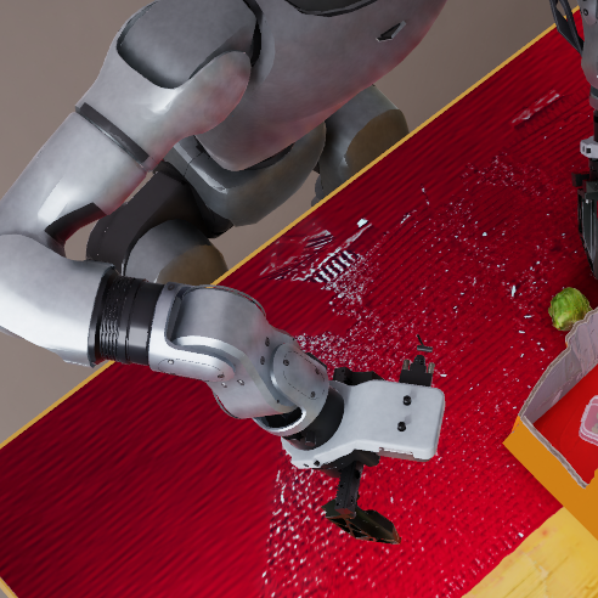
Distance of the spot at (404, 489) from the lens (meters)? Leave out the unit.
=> 1.40
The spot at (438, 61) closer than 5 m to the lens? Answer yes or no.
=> Yes
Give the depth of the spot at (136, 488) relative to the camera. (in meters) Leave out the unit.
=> 1.39
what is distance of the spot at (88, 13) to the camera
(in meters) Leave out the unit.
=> 2.49
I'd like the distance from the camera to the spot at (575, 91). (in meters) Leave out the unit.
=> 1.59
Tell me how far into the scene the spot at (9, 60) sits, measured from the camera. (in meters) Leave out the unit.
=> 2.44
